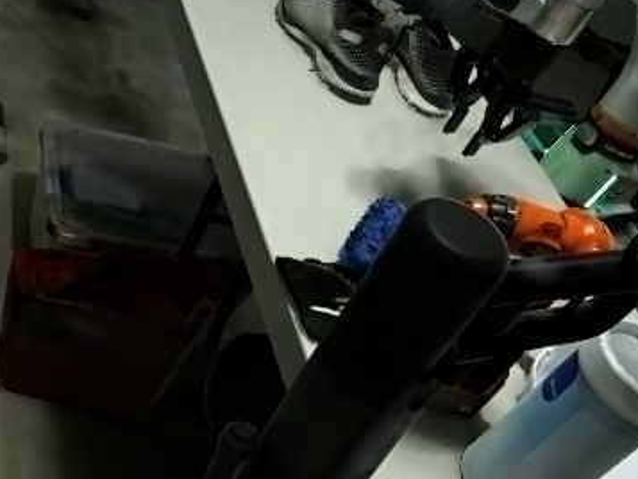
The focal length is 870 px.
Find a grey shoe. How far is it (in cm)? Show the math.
Position in the image: (356, 63)
Opposite edges: (314, 54), (373, 6)
Size in the image = √((373 − 314)² + (54 − 6)²) = 76 px
Actual size ≈ 11.6 cm
Depth = focal length × actual size ÷ size in the image = 870 × 11.6 ÷ 76 = 132.8 cm
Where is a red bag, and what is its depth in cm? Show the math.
Position in the image: (124, 356)
Opposite edges: (3, 302), (190, 348)
Size in the image = √((190 − 3)² + (348 − 302)²) = 193 px
Actual size ≈ 37.4 cm
Depth = focal length × actual size ÷ size in the image = 870 × 37.4 ÷ 193 = 168.6 cm
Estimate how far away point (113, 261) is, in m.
1.775
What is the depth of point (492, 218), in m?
0.773
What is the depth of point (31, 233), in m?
2.157
